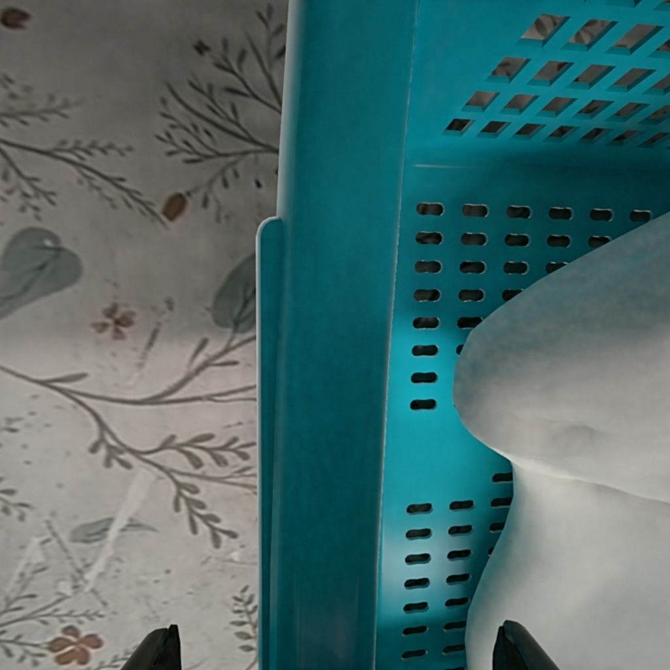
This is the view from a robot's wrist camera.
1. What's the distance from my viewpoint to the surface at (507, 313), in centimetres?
I'd estimate 13.8 cm.
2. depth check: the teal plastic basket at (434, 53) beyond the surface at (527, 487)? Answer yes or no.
No.
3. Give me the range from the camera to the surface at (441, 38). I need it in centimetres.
10.8 cm or so.
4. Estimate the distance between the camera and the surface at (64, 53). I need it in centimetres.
It's about 14.9 cm away.
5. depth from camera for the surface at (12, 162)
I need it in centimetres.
Somewhere near 15.0 cm.
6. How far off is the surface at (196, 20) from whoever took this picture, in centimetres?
Its depth is about 15.4 cm.
